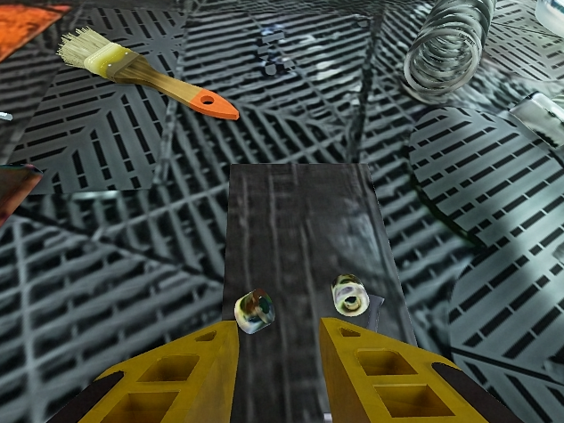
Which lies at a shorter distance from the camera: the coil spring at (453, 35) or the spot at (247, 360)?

The spot at (247, 360)

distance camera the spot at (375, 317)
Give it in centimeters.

Around 13.9 cm

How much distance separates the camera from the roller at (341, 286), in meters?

Around 0.133 m

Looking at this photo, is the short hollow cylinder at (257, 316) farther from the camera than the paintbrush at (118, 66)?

No

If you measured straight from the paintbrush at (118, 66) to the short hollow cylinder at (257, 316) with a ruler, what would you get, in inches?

Around 9.2 in

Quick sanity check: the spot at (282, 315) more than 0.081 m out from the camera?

Yes

